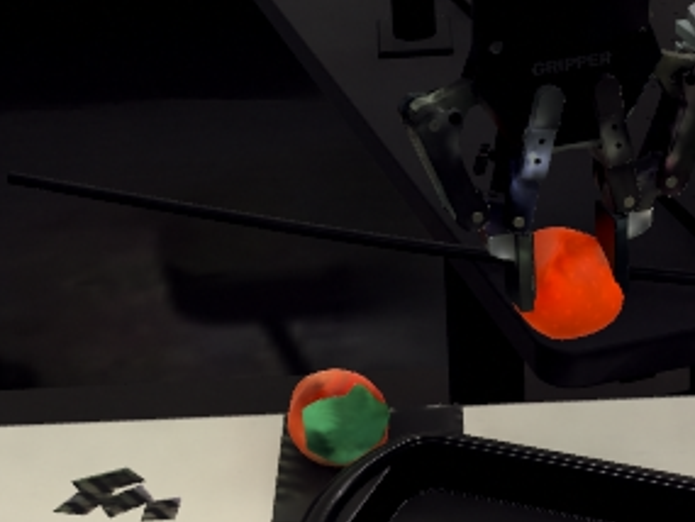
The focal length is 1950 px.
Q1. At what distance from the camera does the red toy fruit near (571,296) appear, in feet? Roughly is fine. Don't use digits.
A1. Three feet

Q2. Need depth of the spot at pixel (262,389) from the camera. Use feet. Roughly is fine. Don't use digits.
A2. Nine feet

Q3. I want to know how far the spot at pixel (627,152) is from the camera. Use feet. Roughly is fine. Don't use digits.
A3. Three feet

